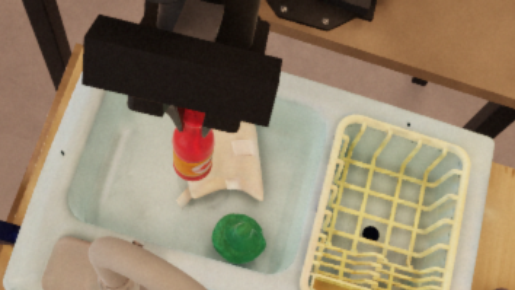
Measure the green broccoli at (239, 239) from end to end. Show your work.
Actual size: about 4.9 cm
Endpoints: (219, 219), (257, 257)
Size in pixels = sqrt((257 - 219)^2 + (257 - 219)^2) = 54 px
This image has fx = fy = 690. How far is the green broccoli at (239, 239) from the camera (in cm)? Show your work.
Depth = focal length * actual size / size in pixels = 690 * 4.9 / 54 = 62.6 cm
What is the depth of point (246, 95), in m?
0.326
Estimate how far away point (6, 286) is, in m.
0.553
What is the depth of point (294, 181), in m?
0.683
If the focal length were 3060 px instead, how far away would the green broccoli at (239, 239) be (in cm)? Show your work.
Depth = focal length * actual size / size in pixels = 3060 * 4.9 / 54 = 277.7 cm
